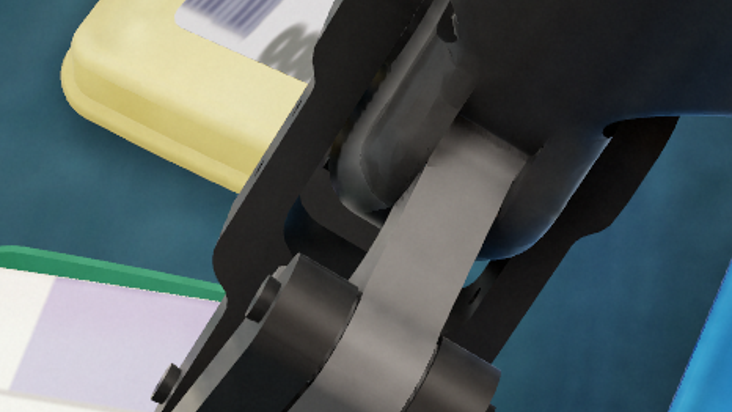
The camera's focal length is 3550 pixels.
Is the point at 349,395 located more distant from the camera compared to the point at 550,313?
No.

How far off is the point at 349,395 from the point at 707,167? Answer in centimetres.
That's roughly 23.9 centimetres.

Distance of the point at 54,186 from the lens? Answer in centimetres.
Roughly 61.7 centimetres from the viewpoint.

what is distance between the point at 550,313 and the point at 35,2
Answer in centimetres.
They're about 12.3 centimetres apart.

is the point at 407,233 further away than 52 centimetres from cam
No.

